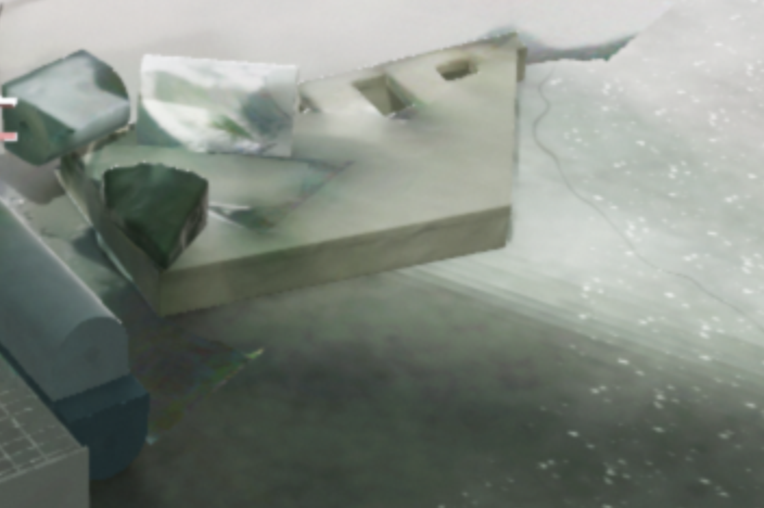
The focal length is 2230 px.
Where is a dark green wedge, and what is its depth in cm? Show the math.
Position in the image: (159, 202)
Opposite edges: (123, 233), (182, 169)
Size in pixels = √((182 − 123)² + (233 − 169)²) = 87 px
Real size ≈ 17.6 cm
Distance = focal length × real size / size in pixels = 2230 × 17.6 / 87 = 451.1 cm
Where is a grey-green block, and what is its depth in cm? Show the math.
Position in the image: (96, 109)
Opposite edges: (42, 65), (78, 147)
Size in pixels = √((78 − 42)² + (147 − 65)²) = 90 px
Real size ≈ 19.8 cm
Distance = focal length × real size / size in pixels = 2230 × 19.8 / 90 = 490.6 cm
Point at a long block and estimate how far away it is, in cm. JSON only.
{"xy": [118, 417], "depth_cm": 401.5}
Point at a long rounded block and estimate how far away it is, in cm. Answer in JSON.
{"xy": [48, 318], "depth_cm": 397.4}
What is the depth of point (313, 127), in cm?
484.1
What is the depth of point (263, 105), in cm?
469.1
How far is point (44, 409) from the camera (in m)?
4.005
